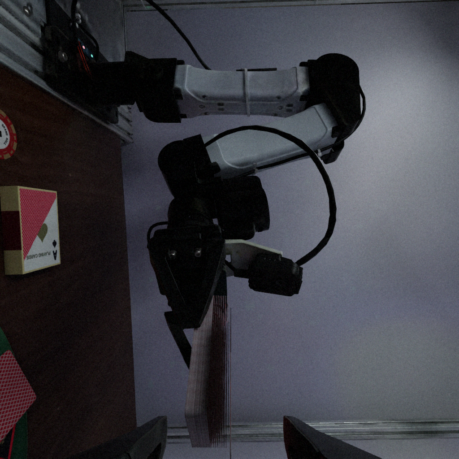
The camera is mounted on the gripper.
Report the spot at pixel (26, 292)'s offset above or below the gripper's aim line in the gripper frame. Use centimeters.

up 3.9

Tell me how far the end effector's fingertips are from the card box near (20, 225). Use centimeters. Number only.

27.5

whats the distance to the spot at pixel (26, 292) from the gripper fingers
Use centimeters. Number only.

28.5

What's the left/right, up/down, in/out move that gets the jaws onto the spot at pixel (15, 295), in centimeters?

left 22.8 / up 4.0 / forward 15.1

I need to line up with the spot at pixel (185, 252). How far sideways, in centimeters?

left 3.5

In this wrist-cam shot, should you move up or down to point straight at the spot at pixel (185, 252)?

up

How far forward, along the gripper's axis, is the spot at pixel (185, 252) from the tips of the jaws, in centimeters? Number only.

8.5

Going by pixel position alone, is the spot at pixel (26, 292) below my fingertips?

no

